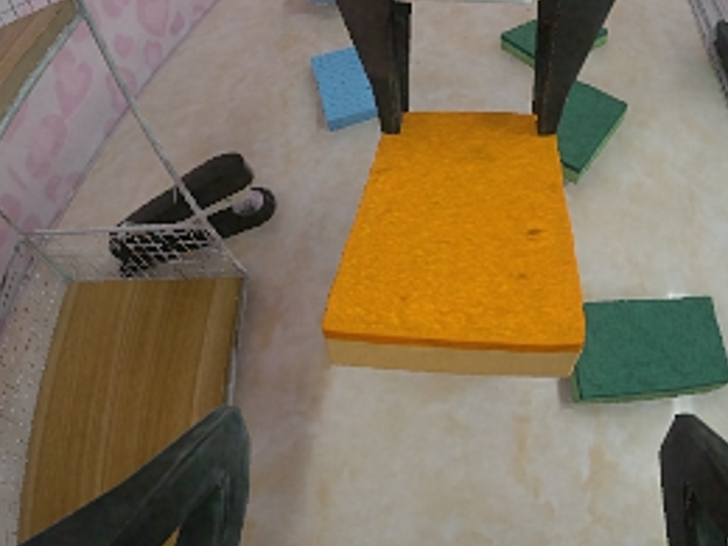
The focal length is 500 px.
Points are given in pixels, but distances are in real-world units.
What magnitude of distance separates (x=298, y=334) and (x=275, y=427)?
70 mm

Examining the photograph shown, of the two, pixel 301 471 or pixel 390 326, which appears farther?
pixel 301 471

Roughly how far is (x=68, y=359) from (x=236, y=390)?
0.534ft

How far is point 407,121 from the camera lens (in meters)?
0.190

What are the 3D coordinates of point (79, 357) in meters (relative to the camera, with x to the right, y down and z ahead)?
(-0.243, 0.070, 0.371)

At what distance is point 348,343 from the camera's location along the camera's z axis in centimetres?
12.7

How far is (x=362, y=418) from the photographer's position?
32.4cm

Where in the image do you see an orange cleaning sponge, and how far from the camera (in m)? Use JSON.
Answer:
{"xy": [441, 267], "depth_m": 0.133}

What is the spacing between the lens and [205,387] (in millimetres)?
338

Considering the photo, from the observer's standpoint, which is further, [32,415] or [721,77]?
[721,77]

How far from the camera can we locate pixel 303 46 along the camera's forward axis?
558 mm

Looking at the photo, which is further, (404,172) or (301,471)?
(301,471)

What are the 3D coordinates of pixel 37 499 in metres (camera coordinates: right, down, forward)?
(-0.271, 0.177, 0.314)

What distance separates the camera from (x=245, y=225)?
417 mm

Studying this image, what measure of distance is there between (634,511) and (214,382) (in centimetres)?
29.6

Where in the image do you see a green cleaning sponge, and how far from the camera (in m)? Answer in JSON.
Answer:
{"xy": [676, 348], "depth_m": 0.284}

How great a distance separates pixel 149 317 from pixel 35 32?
250 millimetres

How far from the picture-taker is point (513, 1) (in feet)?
0.277

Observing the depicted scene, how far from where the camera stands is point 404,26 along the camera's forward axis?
0.193 metres
